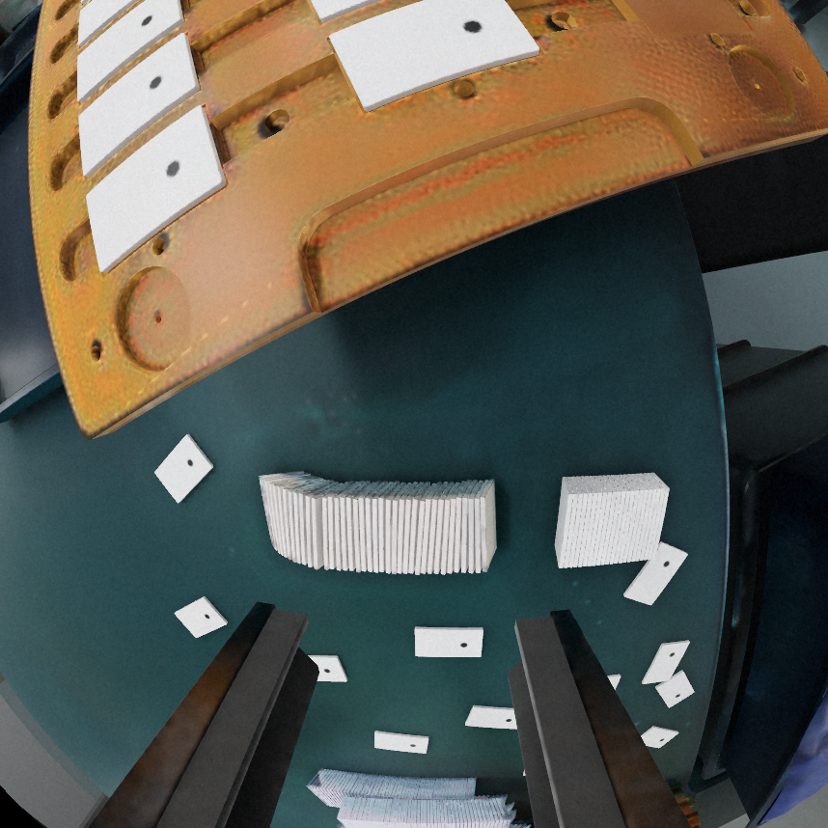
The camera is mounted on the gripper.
hand lined up w/ the point at <650, 495> to within 5 cm? Answer: No.
Estimate how far the crate at <809, 559> sits to the left or right of the gripper tips. Measure in centimeters. Reply in plain English. Answer: The TCP must translate sideways to align with the crate at <809, 559>, by 30.9 cm right.
How far are the pincers' tips from the point at <826, 611>? Measure in centimeters. Reply in plain English. Answer: Measured from the fingertips, the point at <826, 611> is 36.2 cm away.
What's the approach distance from the fingertips to the point at <650, 495>? Measure in centimeters. Reply in plain English. Answer: The forward distance from the fingertips along the gripper's pointing direction to the point at <650, 495> is 7.8 cm.
